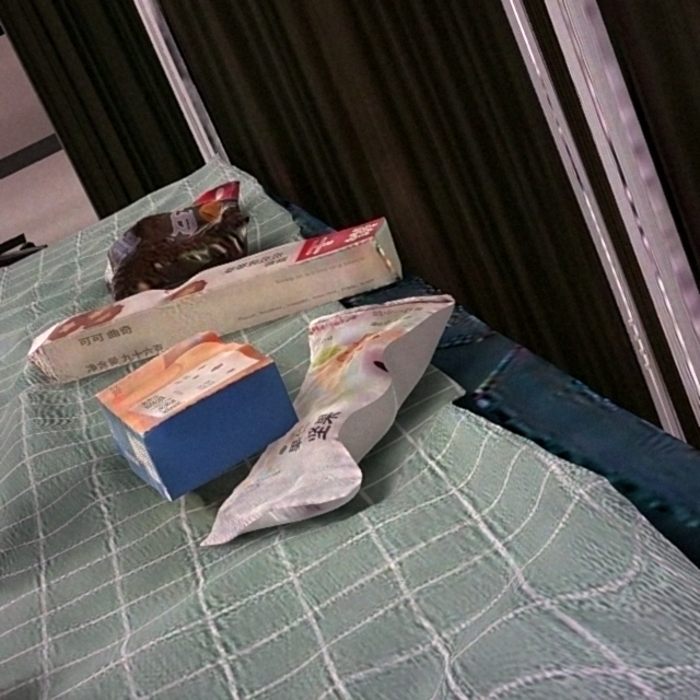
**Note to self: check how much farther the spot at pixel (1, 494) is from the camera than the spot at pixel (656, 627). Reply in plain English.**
Compared with the spot at pixel (656, 627), the spot at pixel (1, 494) is farther from the lens by 46.1 centimetres.

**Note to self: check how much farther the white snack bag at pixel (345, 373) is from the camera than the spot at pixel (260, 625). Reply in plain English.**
Compared with the spot at pixel (260, 625), the white snack bag at pixel (345, 373) is farther from the lens by 16.2 centimetres.

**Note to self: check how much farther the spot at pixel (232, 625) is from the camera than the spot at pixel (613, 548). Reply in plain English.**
Compared with the spot at pixel (613, 548), the spot at pixel (232, 625) is farther from the lens by 12.2 centimetres.

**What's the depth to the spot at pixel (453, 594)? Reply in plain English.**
From where the picture was taken, the spot at pixel (453, 594) is about 70.3 centimetres away.

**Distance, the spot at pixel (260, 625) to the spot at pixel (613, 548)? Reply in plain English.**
The 3D distance between the spot at pixel (260, 625) and the spot at pixel (613, 548) comes to 20.2 centimetres.

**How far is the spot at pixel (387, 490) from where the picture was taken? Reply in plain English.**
The range from the camera to the spot at pixel (387, 490) is 84.6 centimetres.

